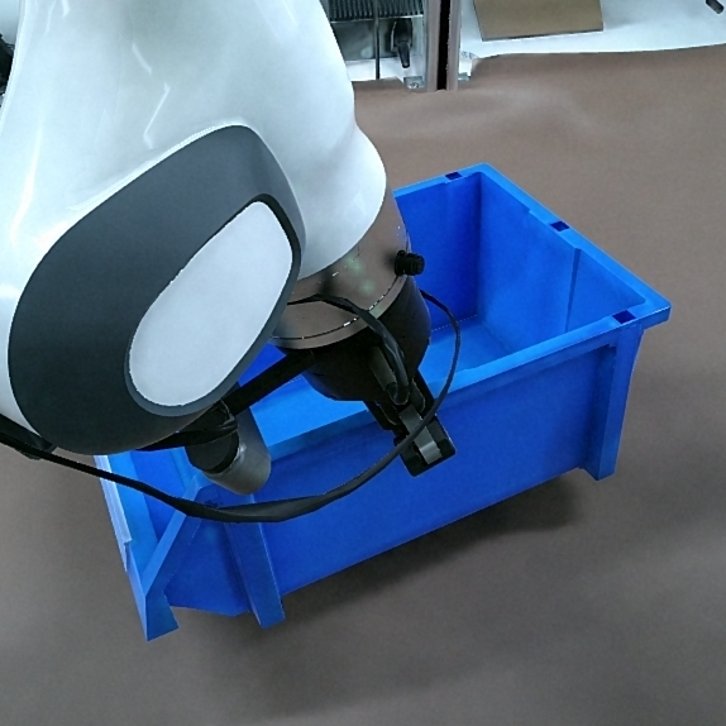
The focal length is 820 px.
> How far away from the viewer does the spot at (133, 46) sit? (in cm)
The spot at (133, 46) sits about 22.7 cm away.
> Does the spot at (153, 163) appear closer to the camera than the spot at (708, 617) in this picture? Return a boolean.
True
> Relative to the camera, is the spot at (18, 621) farther off than the spot at (156, 411)? Return a boolean.
True
> Please tell me the depth of the spot at (636, 261) as seen from the camera. (in cm)
Somewhere near 84.5 cm.
> Depth reading at the spot at (324, 283)? (in cm)
About 32.4 cm from the camera.
> dist the spot at (133, 46) to the spot at (153, 163)? (in cm)
Best guess: 3.2 cm.
